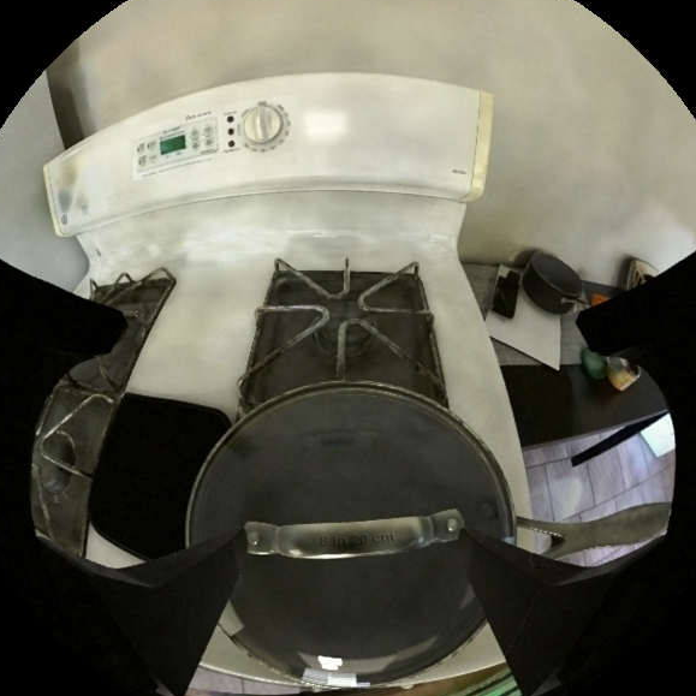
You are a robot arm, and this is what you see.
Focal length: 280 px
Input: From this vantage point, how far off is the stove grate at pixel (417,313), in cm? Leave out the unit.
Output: 31.6
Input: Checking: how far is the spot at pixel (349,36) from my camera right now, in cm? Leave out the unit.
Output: 29.0
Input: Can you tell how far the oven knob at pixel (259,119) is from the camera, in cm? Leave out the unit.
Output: 24.9
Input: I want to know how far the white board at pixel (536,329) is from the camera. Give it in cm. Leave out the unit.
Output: 56.1
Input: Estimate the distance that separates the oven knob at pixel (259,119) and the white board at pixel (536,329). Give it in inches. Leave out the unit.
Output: 26.3
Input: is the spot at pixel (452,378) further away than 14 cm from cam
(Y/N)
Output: Y
